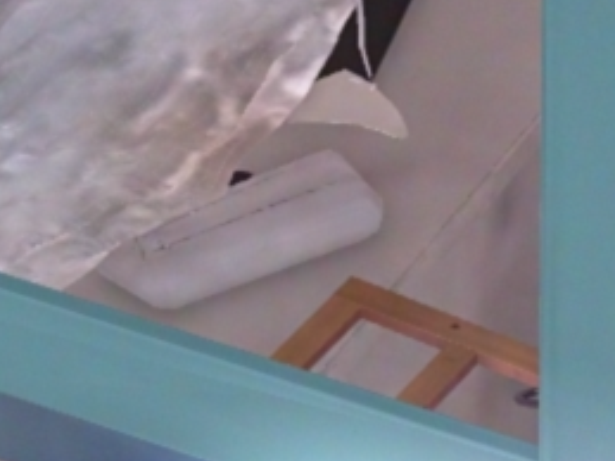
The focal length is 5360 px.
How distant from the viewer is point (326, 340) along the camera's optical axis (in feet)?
10.089

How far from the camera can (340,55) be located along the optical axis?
11.108 ft

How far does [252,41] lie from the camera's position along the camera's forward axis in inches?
112.63

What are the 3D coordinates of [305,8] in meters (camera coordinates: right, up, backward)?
(-0.001, 0.120, -2.889)

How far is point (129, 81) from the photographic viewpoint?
2.816m

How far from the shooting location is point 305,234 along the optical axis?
322.7cm

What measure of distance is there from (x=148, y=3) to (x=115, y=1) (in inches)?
0.70

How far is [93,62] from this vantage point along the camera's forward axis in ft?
9.257

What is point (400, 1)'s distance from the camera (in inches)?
135.00

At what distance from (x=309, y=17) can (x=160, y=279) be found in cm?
35.6

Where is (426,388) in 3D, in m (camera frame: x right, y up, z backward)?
(0.067, -0.090, -3.040)

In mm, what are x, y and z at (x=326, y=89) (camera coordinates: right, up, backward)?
(10, 75, -2863)

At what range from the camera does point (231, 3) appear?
9.465 feet

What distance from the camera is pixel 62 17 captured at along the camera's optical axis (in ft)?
9.371
